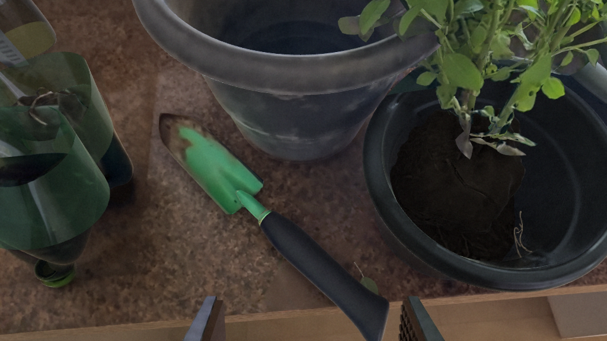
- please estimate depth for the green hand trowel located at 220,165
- 45.2 cm.
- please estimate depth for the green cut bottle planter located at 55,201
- 28.9 cm.
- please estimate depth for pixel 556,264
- 28.0 cm.
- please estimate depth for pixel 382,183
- 30.8 cm.
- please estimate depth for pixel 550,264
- 28.3 cm.
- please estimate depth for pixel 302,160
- 45.4 cm.
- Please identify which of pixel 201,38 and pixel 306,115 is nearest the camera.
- The nearer one is pixel 201,38.
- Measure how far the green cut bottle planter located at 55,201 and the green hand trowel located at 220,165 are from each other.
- About 18.7 cm, straight-line.
